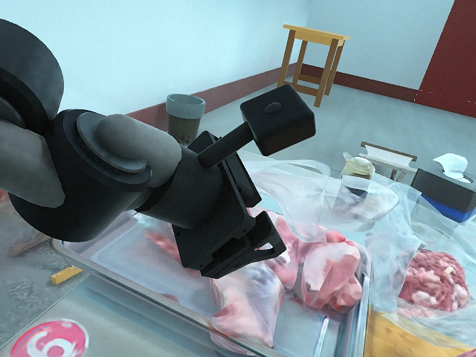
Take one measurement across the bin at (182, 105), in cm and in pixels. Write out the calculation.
True size ≈ 19.5 cm
Opposite edges: (168, 116), (200, 121)
Size in the image = √((200 − 168)² + (121 − 116)²) = 32 px
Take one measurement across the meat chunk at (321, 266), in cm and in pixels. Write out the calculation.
True size ≈ 6.8 cm
Opposite edges: (307, 254), (344, 285)
Size in the image = √((344 − 307)² + (285 − 254)²) = 48 px
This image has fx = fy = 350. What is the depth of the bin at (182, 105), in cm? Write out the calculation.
Distance = focal length × true size ÷ size in the image = 350 × 19.5 ÷ 32 = 213.3 cm
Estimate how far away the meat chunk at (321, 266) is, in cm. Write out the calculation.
Distance = focal length × true size ÷ size in the image = 350 × 6.8 ÷ 48 = 49.6 cm
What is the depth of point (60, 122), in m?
0.17
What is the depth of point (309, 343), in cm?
44.9
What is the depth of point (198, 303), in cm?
47.5
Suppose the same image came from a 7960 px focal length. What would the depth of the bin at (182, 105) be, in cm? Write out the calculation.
Distance = focal length × true size ÷ size in the image = 7960 × 19.5 ÷ 32 = 4850.6 cm
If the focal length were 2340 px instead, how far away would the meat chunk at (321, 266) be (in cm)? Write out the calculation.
Distance = focal length × true size ÷ size in the image = 2340 × 6.8 ÷ 48 = 331.5 cm
